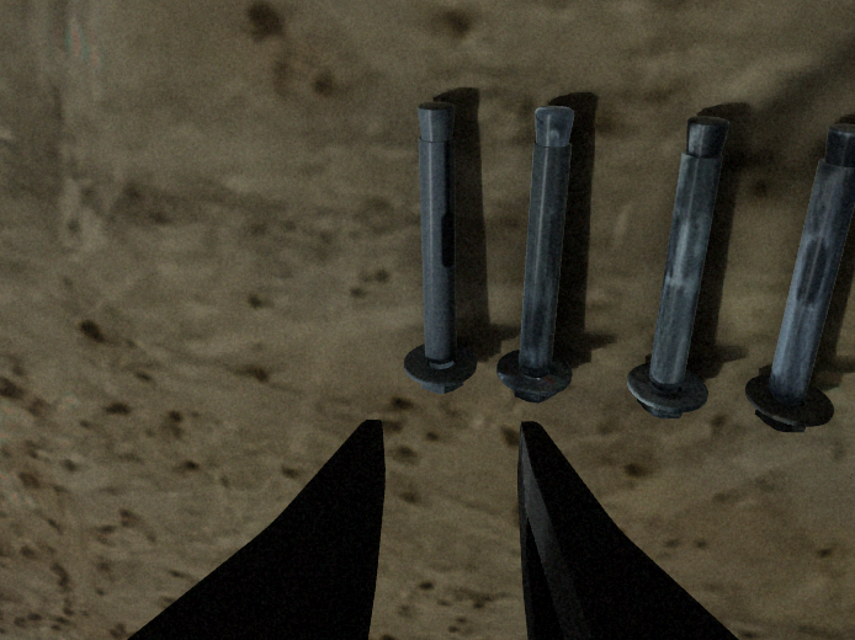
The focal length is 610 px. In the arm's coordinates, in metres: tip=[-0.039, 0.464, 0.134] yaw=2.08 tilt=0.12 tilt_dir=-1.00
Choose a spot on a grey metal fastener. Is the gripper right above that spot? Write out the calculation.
Grey metal fastener: pixel (665, 373)
Going straight down, the gripper lands at: (489, 243)
Gap right in the picture ≈ 0.052 m
Gap up in the picture ≈ -0.030 m
Picture right, in the arm's axes = (cos(yaw), sin(yaw)) = (cos(2.08), sin(2.08)) = (-0.487, 0.873)
Picture up, in the arm's axes = (-sin(yaw), cos(yaw)) = (-0.873, -0.487)
Move = gap right · picture right + gap up · picture up = 0.052 · (-0.487, 0.873) + (-0.030) · (-0.873, -0.487) = (0.001, 0.060) m
Target = tip + move = (-0.039, 0.464) + (0.001, 0.060) = (-0.038, 0.524) m
Distance to move = √(0.001² + 0.060²) = 0.060 m
Lined up (within 0.02 m)? 0.060 ≥ 0.02, so no
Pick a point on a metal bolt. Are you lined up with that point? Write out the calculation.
Metal bolt: pixel (842, 149)
Going straight down, the gripper lands at: (489, 243)
Gap right in the picture ≈ 0.083 m
Gap up in the picture ≈ 0.035 m
Picture right, in the arm's axes = (cos(yaw), sin(yaw)) = (cos(2.08), sin(2.08)) = (-0.487, 0.873)
Picture up, in the arm's axes = (-sin(yaw), cos(yaw)) = (-0.873, -0.487)
Move = gap right · picture right + gap up · picture up = 0.083 · (-0.487, 0.873) + 0.035 · (-0.873, -0.487) = (-0.071, 0.055) m
Target = tip + move = (-0.039, 0.464) + (-0.071, 0.055) = (-0.110, 0.519) m
Distance to move = √((-0.071)² + 0.055²) = 0.090 m
Lined up (within 0.02 m)? 0.090 ≥ 0.02, so no
